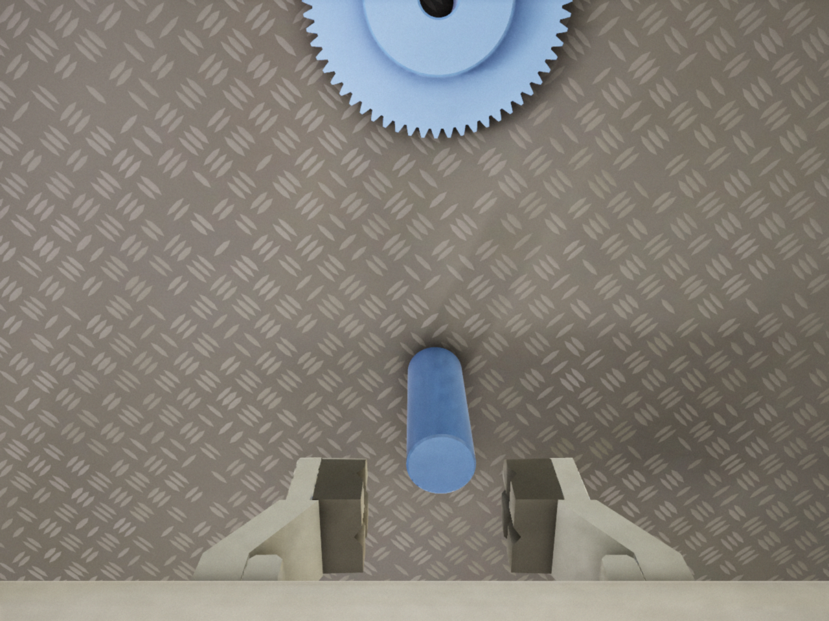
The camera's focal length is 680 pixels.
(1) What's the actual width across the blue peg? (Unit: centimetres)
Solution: 1.6
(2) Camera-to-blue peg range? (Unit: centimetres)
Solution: 17.8
